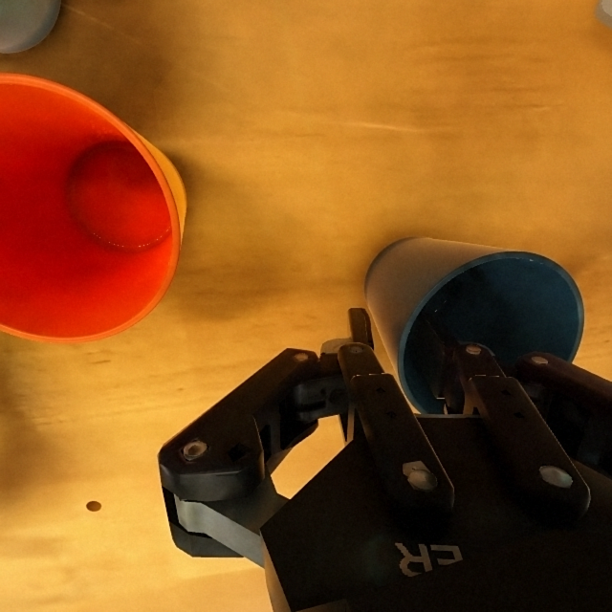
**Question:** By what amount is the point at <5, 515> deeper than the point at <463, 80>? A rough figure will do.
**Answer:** 0.06 meters

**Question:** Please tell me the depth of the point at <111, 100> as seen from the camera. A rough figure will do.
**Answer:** 0.17 meters

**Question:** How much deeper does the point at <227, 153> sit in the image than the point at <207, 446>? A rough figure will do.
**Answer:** 0.10 meters

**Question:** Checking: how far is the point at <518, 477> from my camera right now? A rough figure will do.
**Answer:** 0.07 meters

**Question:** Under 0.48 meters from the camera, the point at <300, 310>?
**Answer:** Yes

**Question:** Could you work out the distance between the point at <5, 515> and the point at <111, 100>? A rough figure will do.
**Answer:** 0.27 meters

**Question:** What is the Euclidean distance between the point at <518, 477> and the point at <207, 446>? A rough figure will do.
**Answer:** 0.06 meters

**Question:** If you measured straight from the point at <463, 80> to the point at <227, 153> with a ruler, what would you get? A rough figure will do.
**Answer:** 0.12 meters

